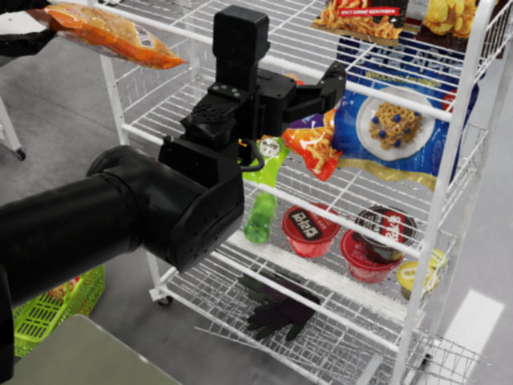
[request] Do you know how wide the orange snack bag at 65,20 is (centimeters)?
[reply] It's about 6.3 centimetres across.
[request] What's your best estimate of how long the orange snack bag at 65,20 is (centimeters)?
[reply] It comes to about 21.1 centimetres.
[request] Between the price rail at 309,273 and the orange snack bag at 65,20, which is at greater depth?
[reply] The price rail, I'd say.
